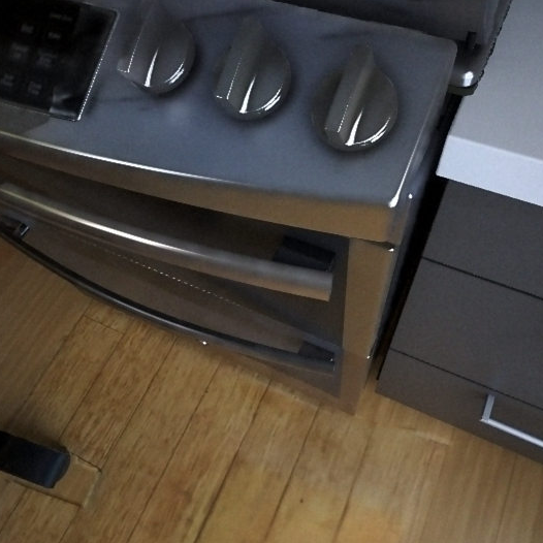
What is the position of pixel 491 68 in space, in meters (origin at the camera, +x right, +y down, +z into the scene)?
(0.146, -0.135, 0.304)

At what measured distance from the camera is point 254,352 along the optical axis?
2.314ft

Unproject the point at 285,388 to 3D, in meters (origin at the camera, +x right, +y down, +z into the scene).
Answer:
(0.034, 0.284, 1.130)

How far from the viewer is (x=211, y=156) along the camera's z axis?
0.306 metres

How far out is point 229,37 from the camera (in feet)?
1.020

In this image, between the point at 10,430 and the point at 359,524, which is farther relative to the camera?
the point at 10,430

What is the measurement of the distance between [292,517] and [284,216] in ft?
2.926

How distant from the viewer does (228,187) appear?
30.5 centimetres

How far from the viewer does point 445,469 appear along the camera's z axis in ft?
3.284

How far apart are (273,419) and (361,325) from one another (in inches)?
25.52

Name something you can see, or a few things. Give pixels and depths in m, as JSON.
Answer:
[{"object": "drawer", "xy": [438, 332], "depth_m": 0.618}, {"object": "range knob", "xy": [352, 112], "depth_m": 0.259}]

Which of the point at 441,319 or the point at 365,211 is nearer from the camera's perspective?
the point at 365,211

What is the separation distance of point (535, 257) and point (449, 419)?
0.649 meters

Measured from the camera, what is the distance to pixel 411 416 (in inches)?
41.74

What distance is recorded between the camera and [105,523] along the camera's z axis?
1.049 m

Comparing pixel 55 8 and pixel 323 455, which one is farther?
pixel 323 455

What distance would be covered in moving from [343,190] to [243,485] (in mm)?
936

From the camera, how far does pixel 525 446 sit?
867 mm
